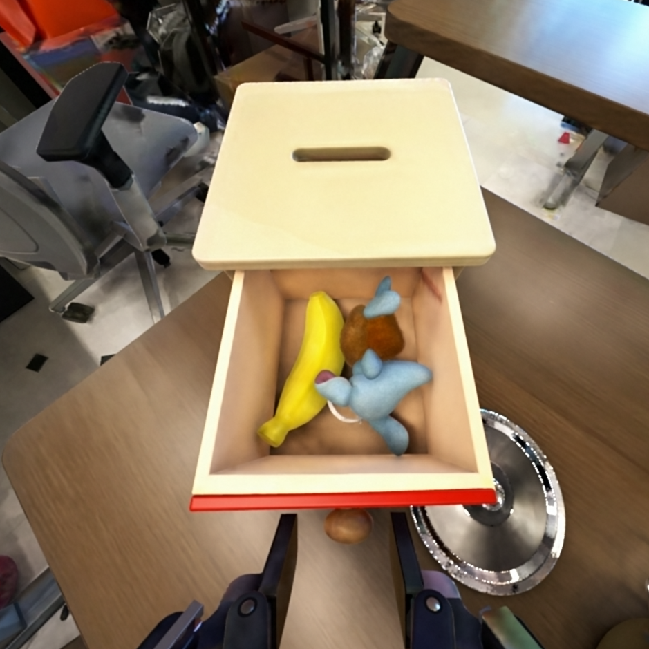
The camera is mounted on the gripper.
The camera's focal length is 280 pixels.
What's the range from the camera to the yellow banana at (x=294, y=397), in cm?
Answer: Approx. 17.7 cm.
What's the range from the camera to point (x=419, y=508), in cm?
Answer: Approx. 18.9 cm.
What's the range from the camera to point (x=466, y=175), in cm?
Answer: Approx. 13.9 cm.
